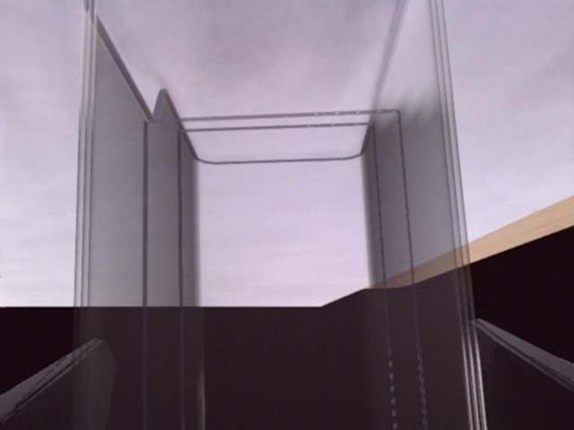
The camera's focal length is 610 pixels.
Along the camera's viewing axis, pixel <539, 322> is 144.2 centimetres out.
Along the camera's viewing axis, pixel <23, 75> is 16.2 centimetres out.
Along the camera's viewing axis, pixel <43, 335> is 128.9 centimetres out.
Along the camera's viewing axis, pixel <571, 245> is 134.3 centimetres out.
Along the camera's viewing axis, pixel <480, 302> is 148.0 centimetres out.
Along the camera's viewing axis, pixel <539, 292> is 145.2 centimetres out.
